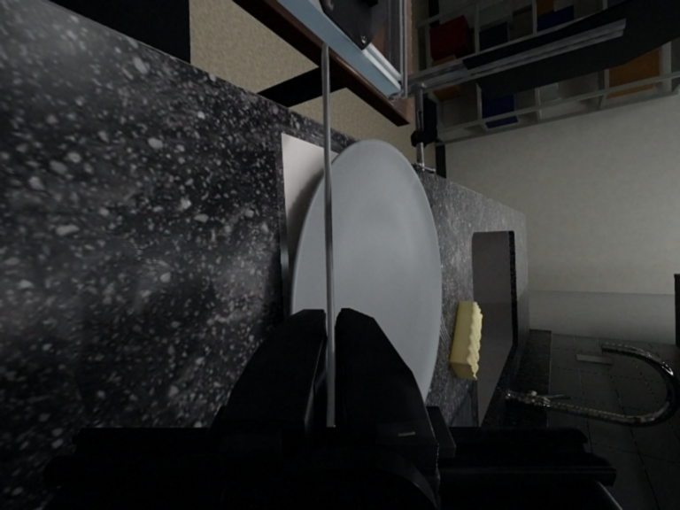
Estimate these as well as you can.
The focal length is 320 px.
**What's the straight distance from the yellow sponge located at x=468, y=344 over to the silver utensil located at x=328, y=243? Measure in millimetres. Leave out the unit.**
461

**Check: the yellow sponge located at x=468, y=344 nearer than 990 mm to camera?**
Yes

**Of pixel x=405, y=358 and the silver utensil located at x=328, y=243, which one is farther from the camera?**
pixel x=405, y=358

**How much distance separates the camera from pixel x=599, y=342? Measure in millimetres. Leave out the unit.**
1523

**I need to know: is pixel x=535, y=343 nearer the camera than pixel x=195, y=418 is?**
No

